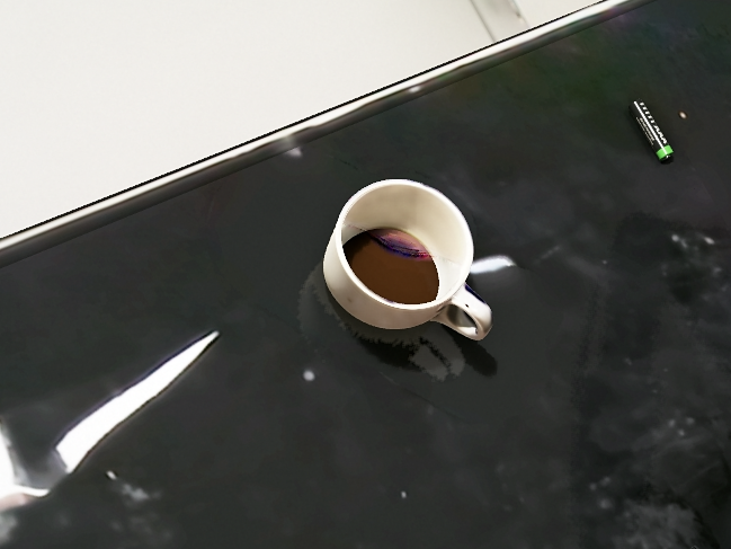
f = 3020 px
**Looking at this photo, what's the depth of pixel (x=427, y=230)? Don't use digits.**
six feet

**How far is pixel (x=264, y=144) away from pixel (x=648, y=531)? Don't use digits.**
one foot

**is the white mug near (x=399, y=281) closer than 4 feet to the camera
Write 1 for yes and 0 for no.**
0

